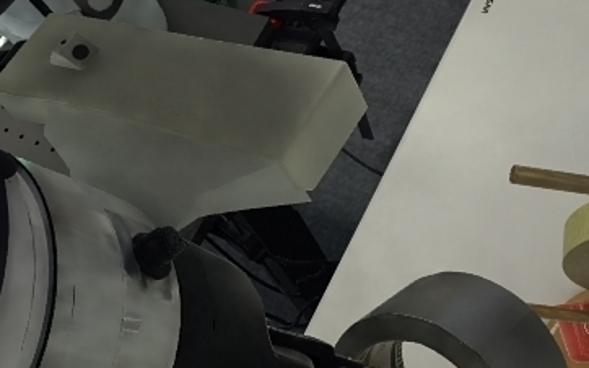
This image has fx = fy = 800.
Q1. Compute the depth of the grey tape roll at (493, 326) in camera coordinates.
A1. 33.2 cm

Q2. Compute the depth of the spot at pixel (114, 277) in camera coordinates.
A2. 20.6 cm

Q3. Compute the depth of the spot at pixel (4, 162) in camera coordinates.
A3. 19.7 cm

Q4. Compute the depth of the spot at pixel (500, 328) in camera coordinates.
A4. 33.2 cm

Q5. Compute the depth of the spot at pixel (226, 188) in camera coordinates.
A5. 22.9 cm

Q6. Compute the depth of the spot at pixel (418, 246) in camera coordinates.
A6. 73.4 cm

